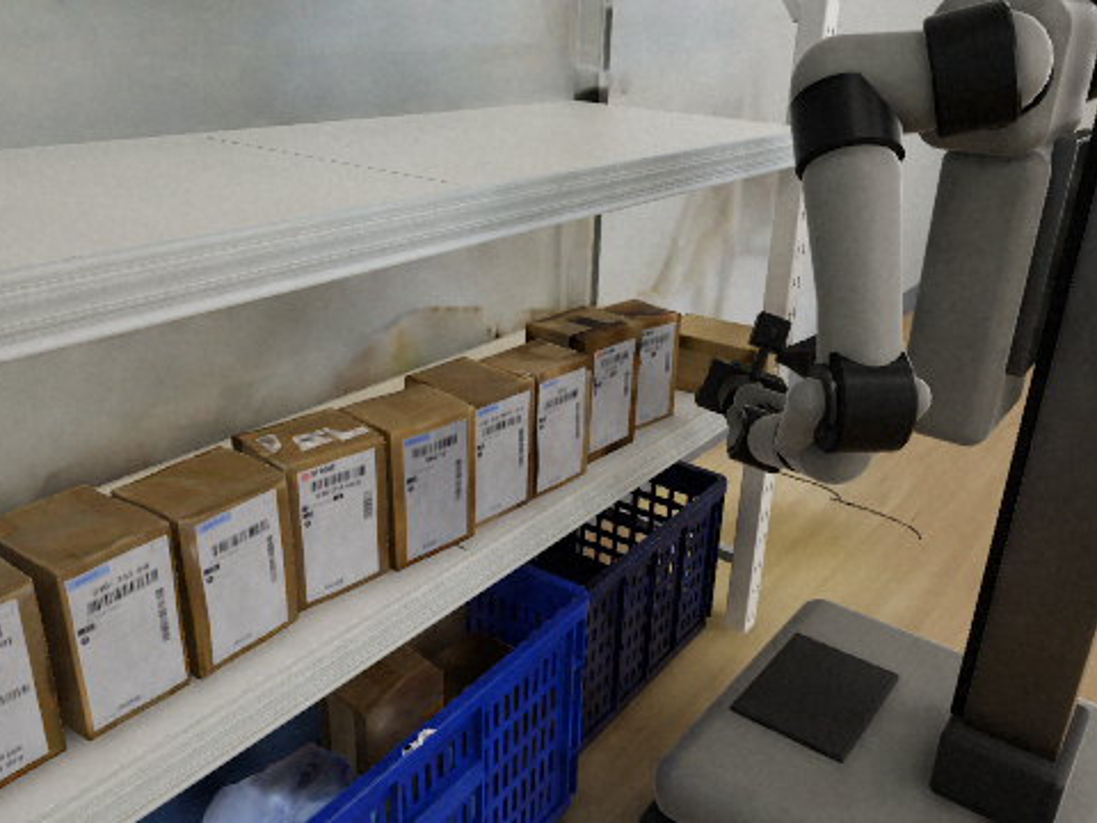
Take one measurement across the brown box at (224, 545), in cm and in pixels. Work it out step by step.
True size ~ 16.4 cm
Endpoints: (186, 459), (267, 639)
Size in pixels = sqrt((267 - 186)**2 + (639 - 459)**2) = 197 px
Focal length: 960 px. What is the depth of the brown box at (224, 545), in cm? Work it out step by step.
Distance = focal length * true size / size in pixels = 960 * 16.4 / 197 = 79.9 cm
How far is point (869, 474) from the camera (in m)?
2.284
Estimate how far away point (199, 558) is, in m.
0.724
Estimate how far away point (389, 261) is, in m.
0.748
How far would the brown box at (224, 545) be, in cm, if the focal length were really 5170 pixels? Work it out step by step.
Distance = focal length * true size / size in pixels = 5170 * 16.4 / 197 = 430.4 cm
